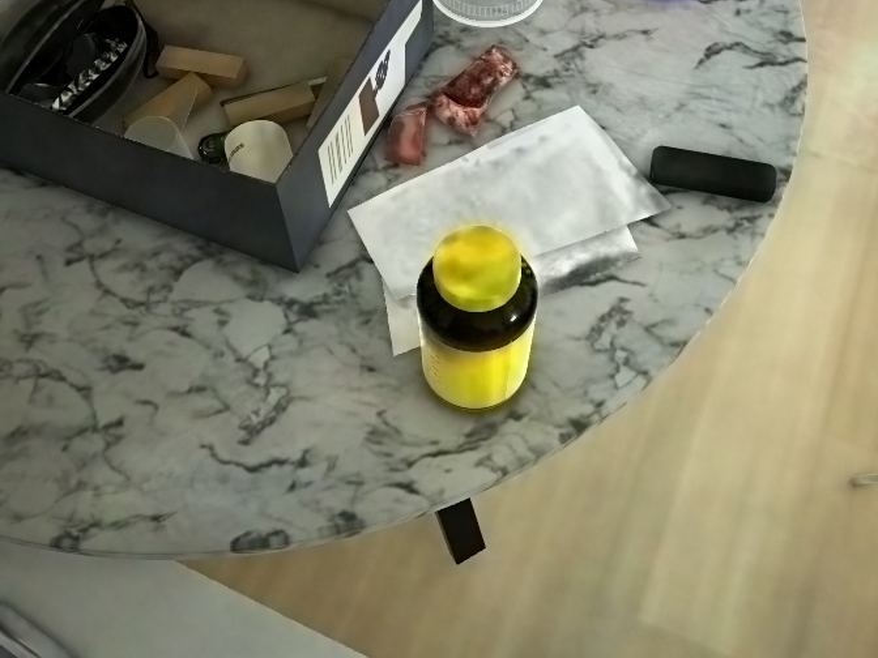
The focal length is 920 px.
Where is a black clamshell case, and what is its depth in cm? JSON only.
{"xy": [80, 59], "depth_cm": 81.3}
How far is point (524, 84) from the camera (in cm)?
83.7
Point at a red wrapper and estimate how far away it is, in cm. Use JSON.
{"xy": [464, 84], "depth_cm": 82.4}
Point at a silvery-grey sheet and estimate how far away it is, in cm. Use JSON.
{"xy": [610, 252], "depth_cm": 74.7}
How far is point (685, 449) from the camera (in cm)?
144.6
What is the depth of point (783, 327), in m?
1.56
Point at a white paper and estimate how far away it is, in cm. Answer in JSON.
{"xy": [582, 193], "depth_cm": 77.2}
